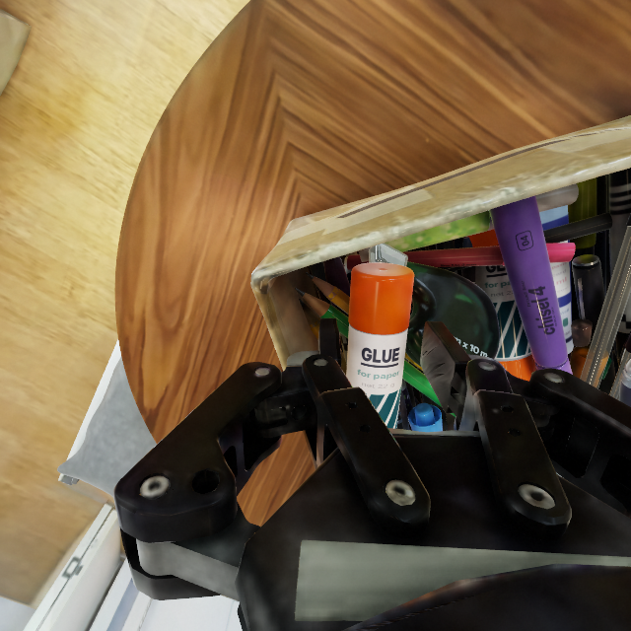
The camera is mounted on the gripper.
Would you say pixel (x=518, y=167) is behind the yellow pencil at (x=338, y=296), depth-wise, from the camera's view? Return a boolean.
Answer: False
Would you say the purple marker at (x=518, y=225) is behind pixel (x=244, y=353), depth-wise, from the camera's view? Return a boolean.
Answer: False
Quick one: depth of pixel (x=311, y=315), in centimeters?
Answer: 20 centimeters
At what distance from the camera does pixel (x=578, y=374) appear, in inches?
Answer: 8 inches
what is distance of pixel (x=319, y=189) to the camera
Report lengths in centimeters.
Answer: 23 centimeters
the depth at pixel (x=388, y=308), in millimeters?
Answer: 160 millimeters
